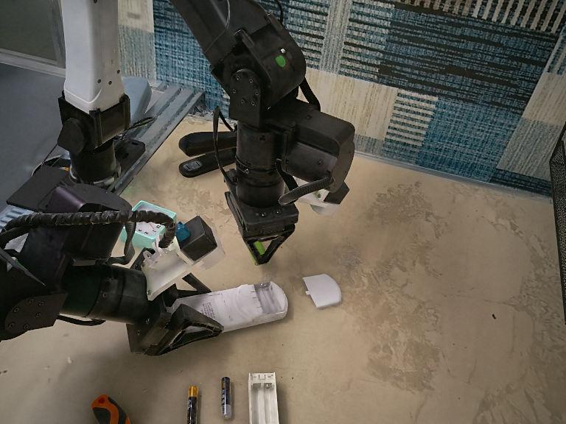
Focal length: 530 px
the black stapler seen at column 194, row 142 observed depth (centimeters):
80.4
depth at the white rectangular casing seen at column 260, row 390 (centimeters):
56.3
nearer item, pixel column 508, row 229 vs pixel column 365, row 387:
pixel column 365, row 387
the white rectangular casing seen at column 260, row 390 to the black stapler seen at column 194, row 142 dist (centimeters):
39.9
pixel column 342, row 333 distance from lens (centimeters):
64.3
